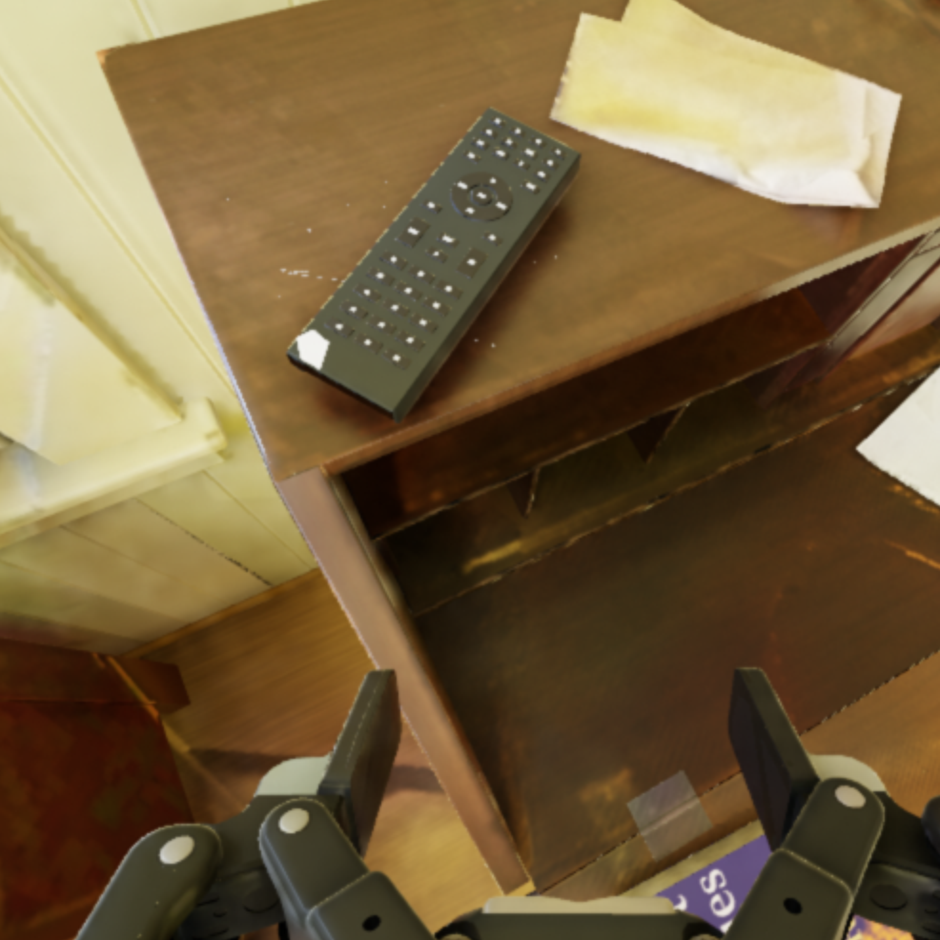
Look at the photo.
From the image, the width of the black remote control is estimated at five centimetres.
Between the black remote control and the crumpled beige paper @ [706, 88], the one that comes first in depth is the black remote control.
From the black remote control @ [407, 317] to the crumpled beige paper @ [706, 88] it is twenty-two centimetres.
